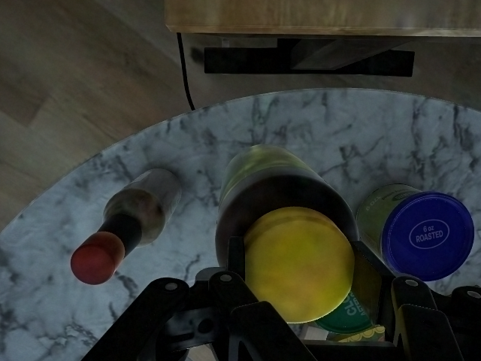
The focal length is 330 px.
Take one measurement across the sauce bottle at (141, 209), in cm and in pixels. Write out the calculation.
Actual span ≈ 4.7 cm
Edge pixels: (122, 188), (162, 232)
Apparent span = √((162 - 122)² + (232 - 188)²) = 59 px
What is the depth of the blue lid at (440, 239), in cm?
32.3
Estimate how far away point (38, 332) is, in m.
0.390
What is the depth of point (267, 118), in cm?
34.7
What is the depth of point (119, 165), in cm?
35.2
